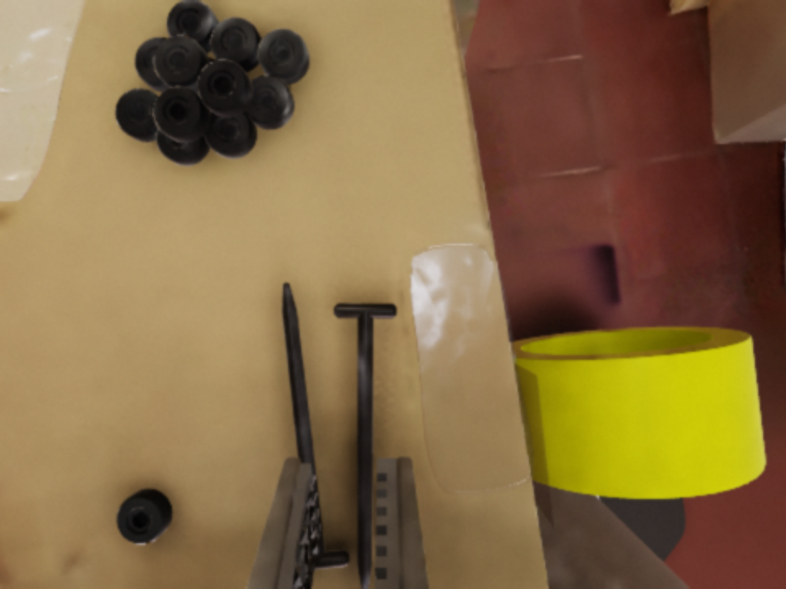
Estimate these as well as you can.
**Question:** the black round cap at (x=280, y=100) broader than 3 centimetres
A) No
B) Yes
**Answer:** A

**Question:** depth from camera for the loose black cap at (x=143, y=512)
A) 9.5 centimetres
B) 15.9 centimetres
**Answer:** B

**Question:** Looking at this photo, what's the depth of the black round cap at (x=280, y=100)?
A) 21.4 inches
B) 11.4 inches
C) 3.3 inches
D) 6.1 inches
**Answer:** D

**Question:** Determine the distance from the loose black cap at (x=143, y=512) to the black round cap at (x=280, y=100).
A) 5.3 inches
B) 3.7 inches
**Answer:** A

